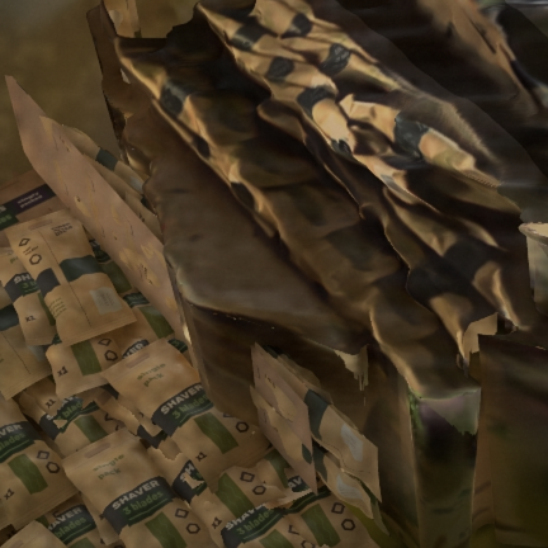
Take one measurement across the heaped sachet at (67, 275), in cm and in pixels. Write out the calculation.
Actual size: about 5.6 cm
Endpoints: (40, 290), (97, 260)
Size in pixels = sqrt((97 - 40)^2 + (290 - 260)^2) = 64 px
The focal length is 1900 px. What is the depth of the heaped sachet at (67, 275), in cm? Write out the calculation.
Distance from the camera = focal length * actual size / size in pixels = 1900 * 5.6 / 64 = 166.2 cm
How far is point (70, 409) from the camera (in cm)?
159.5
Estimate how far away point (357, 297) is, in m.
1.46
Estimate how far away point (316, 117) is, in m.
1.52
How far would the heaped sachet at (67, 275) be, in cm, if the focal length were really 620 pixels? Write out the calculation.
Distance from the camera = focal length * actual size / size in pixels = 620 * 5.6 / 64 = 54.2 cm
